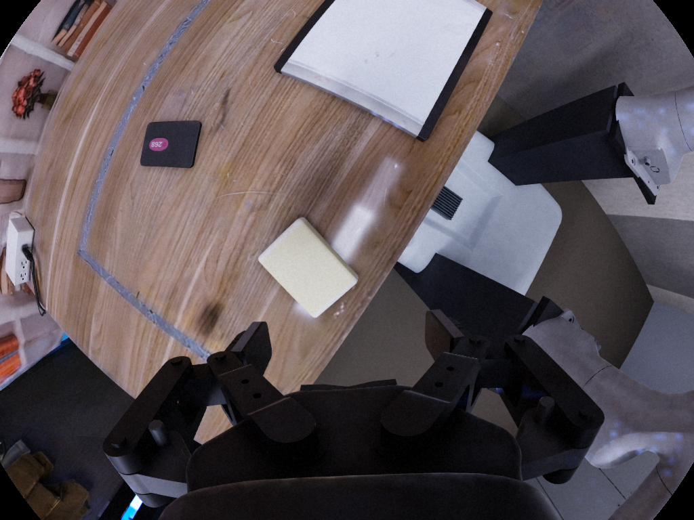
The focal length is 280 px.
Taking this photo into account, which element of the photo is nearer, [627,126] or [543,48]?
[627,126]

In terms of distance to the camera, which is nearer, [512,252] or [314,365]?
[314,365]

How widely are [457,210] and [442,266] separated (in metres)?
0.234

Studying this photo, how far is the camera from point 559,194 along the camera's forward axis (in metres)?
1.180

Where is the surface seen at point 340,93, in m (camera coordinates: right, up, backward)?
(-0.008, 0.199, -0.291)

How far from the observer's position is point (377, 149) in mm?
316

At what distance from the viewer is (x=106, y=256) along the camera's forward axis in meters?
0.330

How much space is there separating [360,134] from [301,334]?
26.6 centimetres

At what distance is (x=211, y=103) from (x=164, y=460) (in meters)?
0.385

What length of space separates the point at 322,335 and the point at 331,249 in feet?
0.383

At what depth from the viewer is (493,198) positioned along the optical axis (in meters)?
0.842

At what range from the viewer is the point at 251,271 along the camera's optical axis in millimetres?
339

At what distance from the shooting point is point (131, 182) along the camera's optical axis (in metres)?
0.312

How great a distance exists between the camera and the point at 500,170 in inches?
31.44

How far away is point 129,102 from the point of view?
0.288 meters

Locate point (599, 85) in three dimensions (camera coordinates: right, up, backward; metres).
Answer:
(0.946, 0.654, -0.573)

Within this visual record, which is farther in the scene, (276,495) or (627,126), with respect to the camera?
(627,126)
